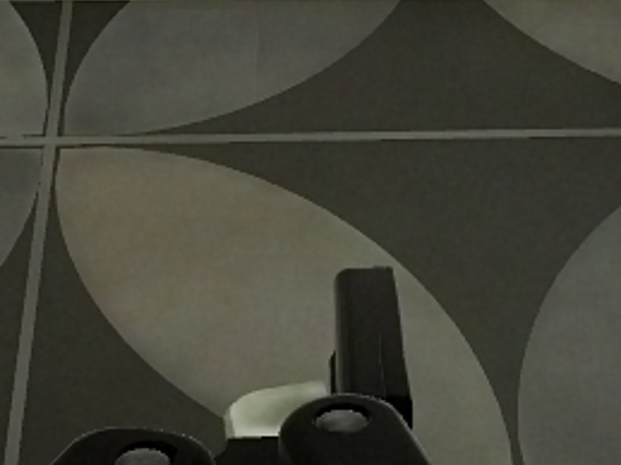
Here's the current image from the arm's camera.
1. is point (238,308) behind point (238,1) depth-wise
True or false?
false
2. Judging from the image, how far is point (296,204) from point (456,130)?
approximately 5.3 cm
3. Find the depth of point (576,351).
approximately 31.3 cm
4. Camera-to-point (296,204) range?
approximately 34.4 cm
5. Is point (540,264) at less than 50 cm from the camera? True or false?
true
